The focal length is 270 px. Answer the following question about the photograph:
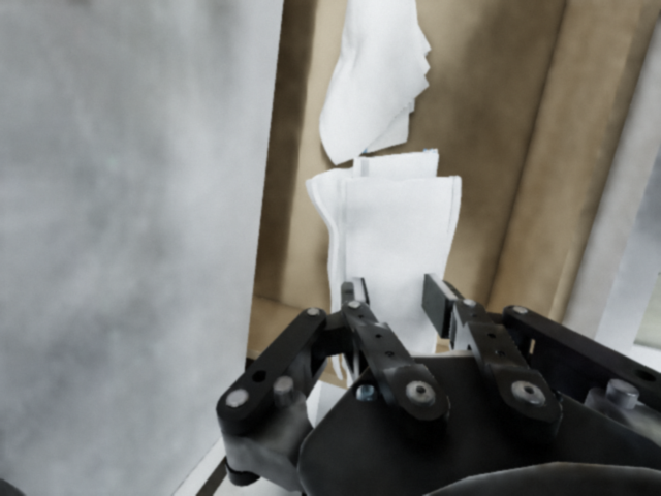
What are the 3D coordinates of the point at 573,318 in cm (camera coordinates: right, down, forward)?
(16.8, 4.9, 18.9)

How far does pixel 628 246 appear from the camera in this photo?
0.157m

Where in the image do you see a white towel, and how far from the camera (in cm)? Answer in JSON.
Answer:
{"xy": [375, 65], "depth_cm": 27.5}

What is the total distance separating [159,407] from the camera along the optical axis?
147 millimetres

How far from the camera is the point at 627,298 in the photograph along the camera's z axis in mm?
160

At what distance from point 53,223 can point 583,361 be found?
17.7cm

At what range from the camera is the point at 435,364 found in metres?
0.089

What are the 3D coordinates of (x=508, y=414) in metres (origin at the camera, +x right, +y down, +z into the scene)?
(0.042, 0.039, 0.064)

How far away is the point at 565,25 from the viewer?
0.877ft

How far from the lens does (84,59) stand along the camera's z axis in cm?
8.7

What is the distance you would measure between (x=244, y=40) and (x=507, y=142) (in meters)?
0.285

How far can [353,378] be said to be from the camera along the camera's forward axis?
10.9 centimetres

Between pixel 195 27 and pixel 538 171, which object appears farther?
pixel 538 171

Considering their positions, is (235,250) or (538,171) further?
(538,171)

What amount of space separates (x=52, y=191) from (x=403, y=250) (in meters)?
0.145

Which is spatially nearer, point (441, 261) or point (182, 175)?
point (182, 175)

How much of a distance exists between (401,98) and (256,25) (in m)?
0.180

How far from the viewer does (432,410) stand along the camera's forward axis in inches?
2.45
